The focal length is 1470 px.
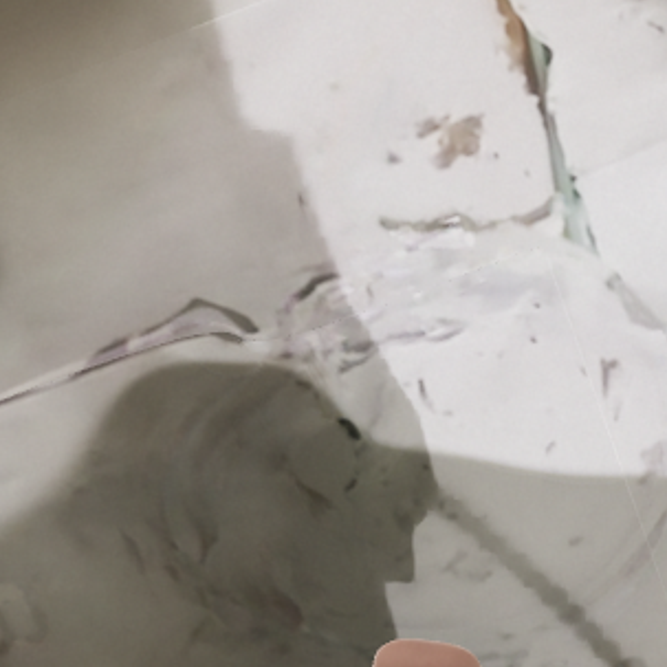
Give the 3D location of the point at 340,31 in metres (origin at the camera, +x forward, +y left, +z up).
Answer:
(0.283, -0.001, 0.058)

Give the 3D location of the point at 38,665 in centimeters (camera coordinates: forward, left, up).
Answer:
(33.2, 6.6, -7.5)

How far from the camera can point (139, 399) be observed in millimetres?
308

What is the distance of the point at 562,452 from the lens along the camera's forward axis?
31.8 centimetres

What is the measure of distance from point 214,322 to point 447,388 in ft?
0.169

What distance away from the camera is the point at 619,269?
0.303m

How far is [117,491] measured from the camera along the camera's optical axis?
0.317 meters

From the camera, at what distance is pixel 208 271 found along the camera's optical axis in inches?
11.79

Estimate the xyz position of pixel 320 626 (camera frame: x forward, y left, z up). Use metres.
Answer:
(0.332, 0.003, -0.066)

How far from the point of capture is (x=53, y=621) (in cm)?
32.8

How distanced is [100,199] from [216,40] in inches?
1.55

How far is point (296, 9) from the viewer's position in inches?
11.05

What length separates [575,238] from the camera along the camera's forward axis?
300 mm

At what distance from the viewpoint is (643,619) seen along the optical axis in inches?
13.18
